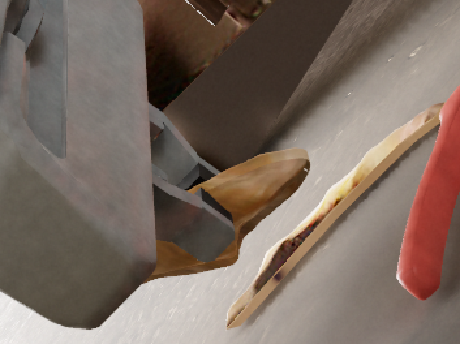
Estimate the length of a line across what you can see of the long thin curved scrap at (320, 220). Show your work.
Actual size ≈ 11.8 cm
Opposite edges: (226, 316), (434, 104)
Apparent size = √((434 - 226)² + (316 - 104)²) = 297 px
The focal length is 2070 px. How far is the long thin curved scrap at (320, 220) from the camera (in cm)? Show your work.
Distance from the camera = focal length · actual size / apparent size = 2070 · 11.8 / 297 = 82.2 cm
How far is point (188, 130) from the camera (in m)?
1.106
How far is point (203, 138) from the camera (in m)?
1.109
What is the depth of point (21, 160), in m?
0.630
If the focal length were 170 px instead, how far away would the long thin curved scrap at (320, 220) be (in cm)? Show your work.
Distance from the camera = focal length · actual size / apparent size = 170 · 11.8 / 297 = 6.8 cm
